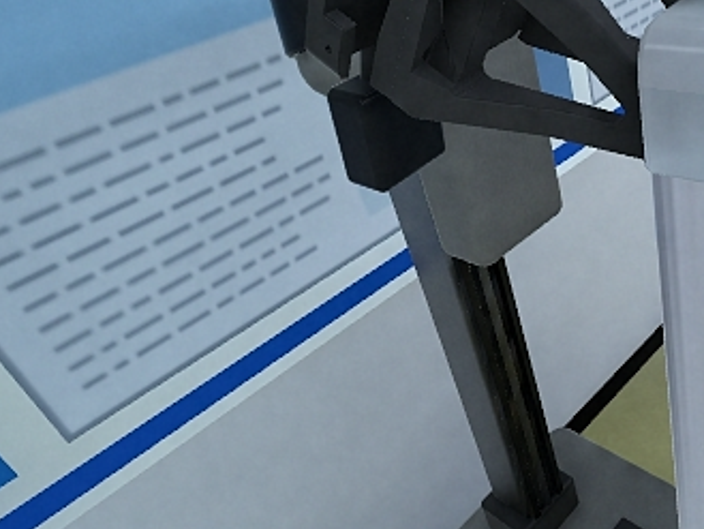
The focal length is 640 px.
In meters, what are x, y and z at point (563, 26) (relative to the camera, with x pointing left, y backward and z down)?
(-0.050, -0.147, -0.058)

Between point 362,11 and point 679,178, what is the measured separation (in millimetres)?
106

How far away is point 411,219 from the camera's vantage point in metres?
0.941

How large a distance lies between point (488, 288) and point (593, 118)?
82.0 cm

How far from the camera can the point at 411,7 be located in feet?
0.540

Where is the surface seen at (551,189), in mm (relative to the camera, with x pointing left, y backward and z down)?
(-259, -813, -99)

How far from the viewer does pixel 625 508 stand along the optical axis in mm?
1236

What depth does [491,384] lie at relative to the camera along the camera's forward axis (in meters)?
1.046

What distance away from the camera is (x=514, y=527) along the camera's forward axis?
1.219 m

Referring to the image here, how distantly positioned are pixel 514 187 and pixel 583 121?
630 millimetres

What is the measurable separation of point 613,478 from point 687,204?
134.8 cm

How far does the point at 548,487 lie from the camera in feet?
4.029

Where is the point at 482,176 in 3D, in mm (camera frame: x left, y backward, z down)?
(-151, -740, -103)

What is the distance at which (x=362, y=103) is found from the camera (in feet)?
0.789

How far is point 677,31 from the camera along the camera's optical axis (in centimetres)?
11.8

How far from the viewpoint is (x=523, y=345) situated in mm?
1046

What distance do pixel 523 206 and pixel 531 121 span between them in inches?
25.30
